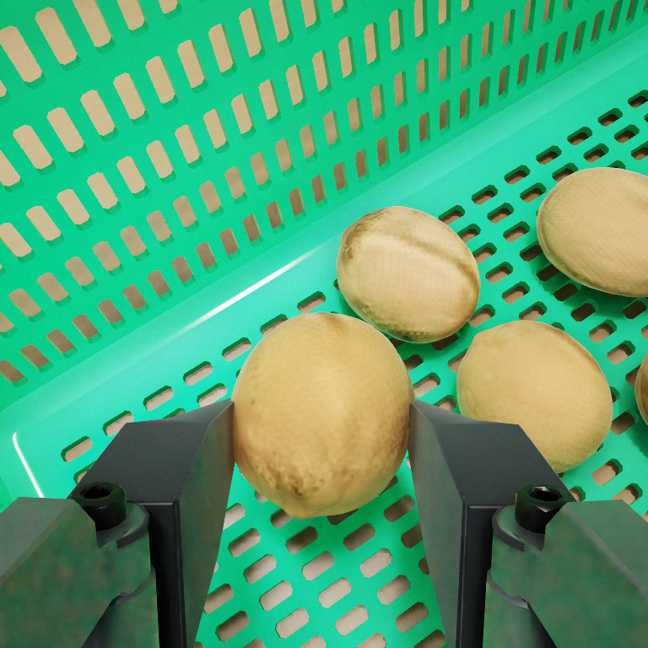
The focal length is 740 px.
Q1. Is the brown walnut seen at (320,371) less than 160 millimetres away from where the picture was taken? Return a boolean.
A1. True

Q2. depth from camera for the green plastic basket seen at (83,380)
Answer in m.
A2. About 0.189 metres.

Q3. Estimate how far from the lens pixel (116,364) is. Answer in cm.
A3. About 19.1 centimetres.

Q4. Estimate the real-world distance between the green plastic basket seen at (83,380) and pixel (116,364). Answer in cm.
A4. About 0.9 centimetres.

